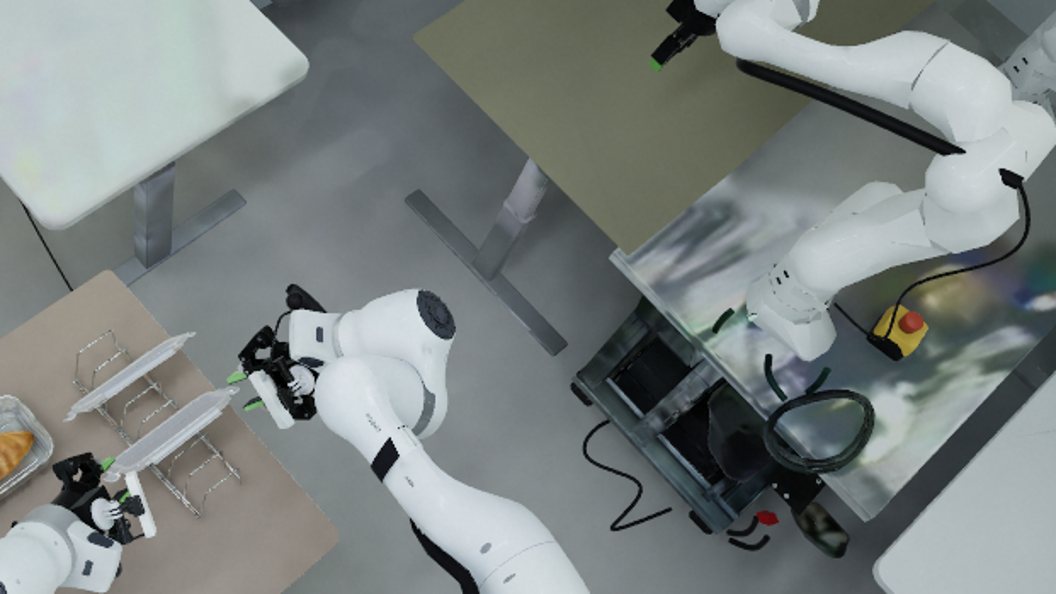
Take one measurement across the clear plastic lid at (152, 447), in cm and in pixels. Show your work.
Physical span: about 23.1 cm
Opposite edges: (107, 481), (234, 387)
Span in the image = sqrt((234 - 107)^2 + (481 - 387)^2) = 158 px
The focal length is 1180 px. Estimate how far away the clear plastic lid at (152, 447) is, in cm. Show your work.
Depth = focal length * physical span / span in the image = 1180 * 23.1 / 158 = 172.5 cm
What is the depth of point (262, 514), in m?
1.836
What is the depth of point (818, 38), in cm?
254.6
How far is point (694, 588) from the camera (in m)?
2.752
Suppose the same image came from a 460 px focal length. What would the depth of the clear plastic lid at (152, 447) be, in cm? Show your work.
Depth = focal length * physical span / span in the image = 460 * 23.1 / 158 = 67.3 cm
